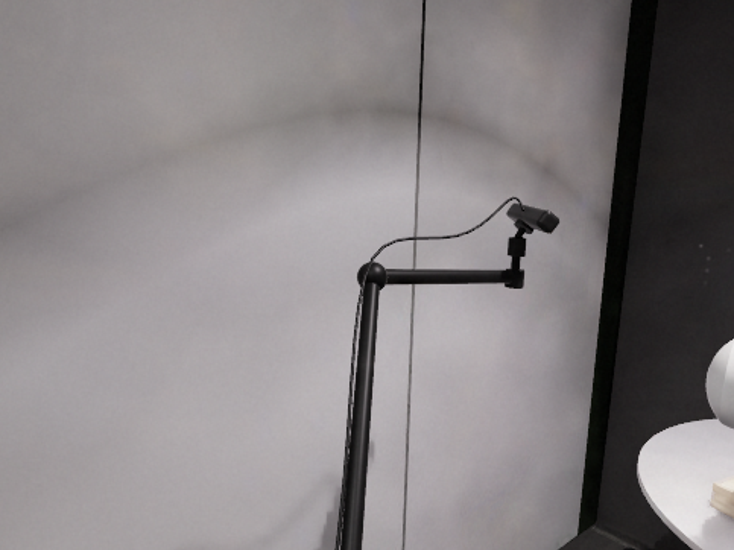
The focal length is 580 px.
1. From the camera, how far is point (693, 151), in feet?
Approx. 6 ft
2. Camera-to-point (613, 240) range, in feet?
Approx. 7 ft
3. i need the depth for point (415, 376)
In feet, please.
Approx. 5 ft
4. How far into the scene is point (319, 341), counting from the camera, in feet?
Approx. 4 ft
